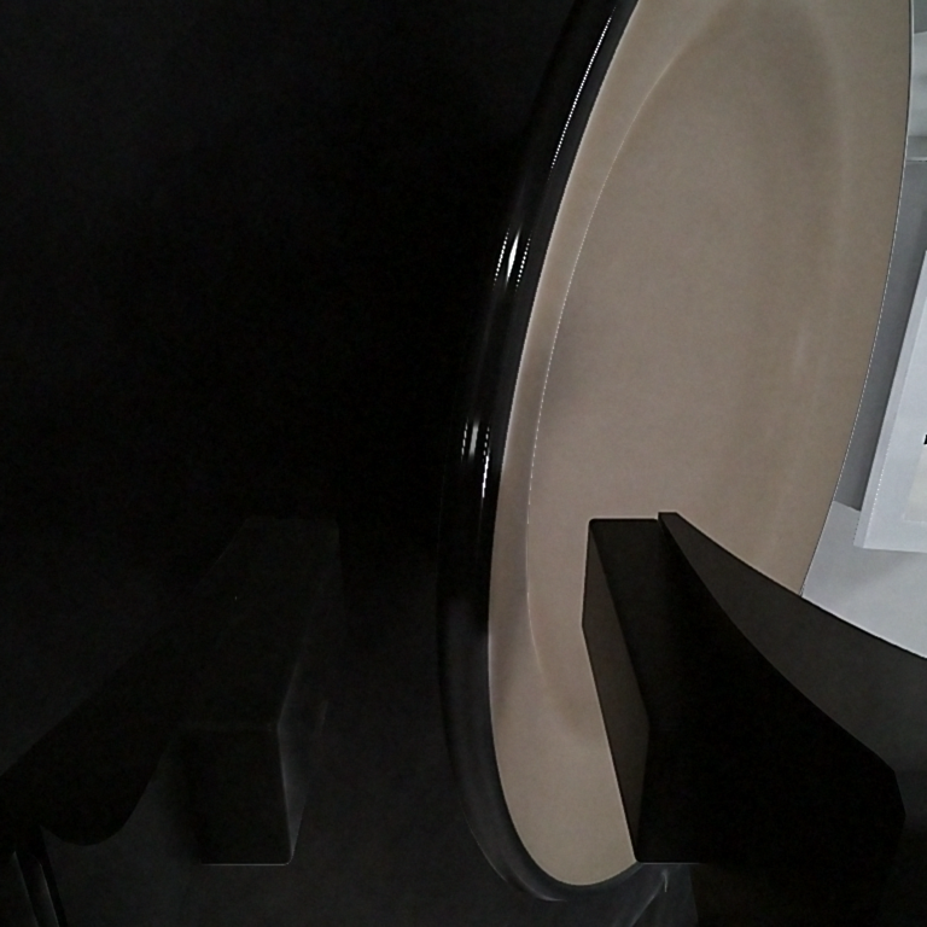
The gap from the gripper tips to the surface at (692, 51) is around 10.7 cm.
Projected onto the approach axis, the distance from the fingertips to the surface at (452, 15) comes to 6.7 cm.
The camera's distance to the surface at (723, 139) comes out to 19.1 cm.
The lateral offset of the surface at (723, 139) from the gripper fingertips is 6.2 cm right.
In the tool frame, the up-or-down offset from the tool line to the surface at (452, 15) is 8.1 cm up.
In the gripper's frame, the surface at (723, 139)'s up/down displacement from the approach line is 5.8 cm up.
